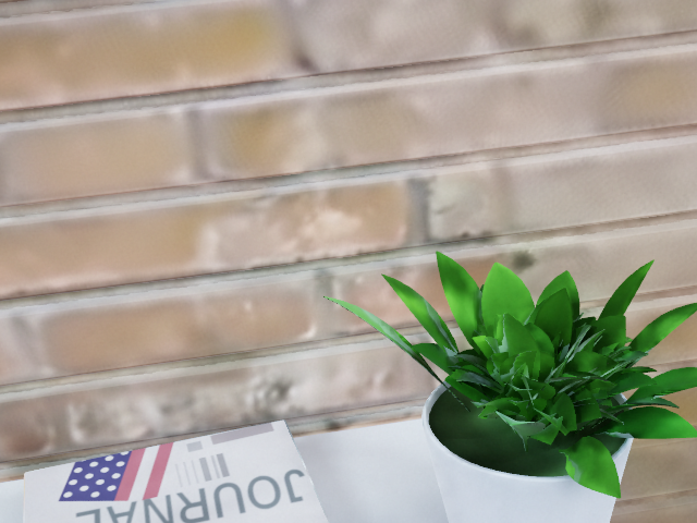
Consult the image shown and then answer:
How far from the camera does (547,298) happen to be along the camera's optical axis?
567mm

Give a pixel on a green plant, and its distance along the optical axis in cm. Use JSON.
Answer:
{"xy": [513, 455], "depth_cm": 53.8}

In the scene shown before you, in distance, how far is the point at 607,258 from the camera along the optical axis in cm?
70.5

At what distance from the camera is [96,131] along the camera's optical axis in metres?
0.61

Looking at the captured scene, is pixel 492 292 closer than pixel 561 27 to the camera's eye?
Yes

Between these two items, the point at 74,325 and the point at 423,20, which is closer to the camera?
the point at 423,20

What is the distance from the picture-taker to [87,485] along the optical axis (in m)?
0.63

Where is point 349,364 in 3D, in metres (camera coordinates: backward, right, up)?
(-0.706, 0.000, -0.070)

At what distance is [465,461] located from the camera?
20.83 inches

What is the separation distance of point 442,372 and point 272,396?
11.9 cm

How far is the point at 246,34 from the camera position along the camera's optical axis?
59.8 cm

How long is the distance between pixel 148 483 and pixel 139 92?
9.24 inches

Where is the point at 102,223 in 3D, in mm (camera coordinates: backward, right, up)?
(-631, -151, 23)

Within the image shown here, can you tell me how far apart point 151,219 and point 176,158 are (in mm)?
43

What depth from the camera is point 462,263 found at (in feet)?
2.25

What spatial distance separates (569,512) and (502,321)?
0.11m

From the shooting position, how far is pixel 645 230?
2.304ft

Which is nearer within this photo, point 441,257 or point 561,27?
point 441,257
